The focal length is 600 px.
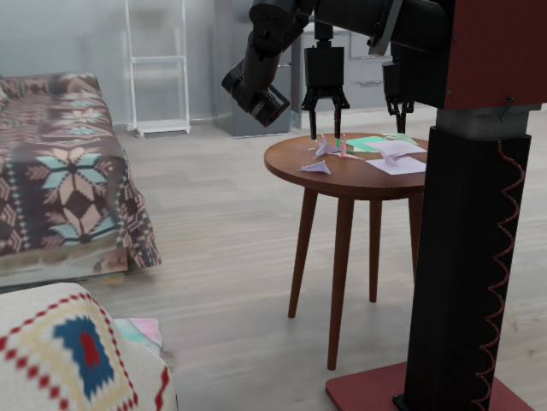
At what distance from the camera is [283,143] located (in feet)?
6.17

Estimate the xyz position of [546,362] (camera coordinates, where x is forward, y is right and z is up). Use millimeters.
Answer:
(1789, 821, -471)

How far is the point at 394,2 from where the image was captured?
41.36 inches

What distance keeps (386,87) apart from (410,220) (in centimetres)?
39.8

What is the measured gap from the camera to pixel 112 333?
1152mm

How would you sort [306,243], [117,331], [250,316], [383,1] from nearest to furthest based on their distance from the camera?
[383,1] < [117,331] < [306,243] < [250,316]

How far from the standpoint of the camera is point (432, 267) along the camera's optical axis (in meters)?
1.36

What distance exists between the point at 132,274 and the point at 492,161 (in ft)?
5.04

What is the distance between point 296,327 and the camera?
196.7 cm

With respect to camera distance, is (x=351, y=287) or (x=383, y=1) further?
(x=351, y=287)

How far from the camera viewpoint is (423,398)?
4.785 ft

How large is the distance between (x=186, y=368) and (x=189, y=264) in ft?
2.34

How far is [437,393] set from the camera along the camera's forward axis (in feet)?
4.59

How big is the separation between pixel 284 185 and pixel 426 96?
2239 mm

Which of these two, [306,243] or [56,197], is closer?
[306,243]

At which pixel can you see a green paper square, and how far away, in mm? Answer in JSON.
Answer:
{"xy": [359, 143], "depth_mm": 1868}

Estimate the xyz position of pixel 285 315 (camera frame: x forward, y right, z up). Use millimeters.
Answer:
(2039, 40, -376)

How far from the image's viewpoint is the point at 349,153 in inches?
69.52
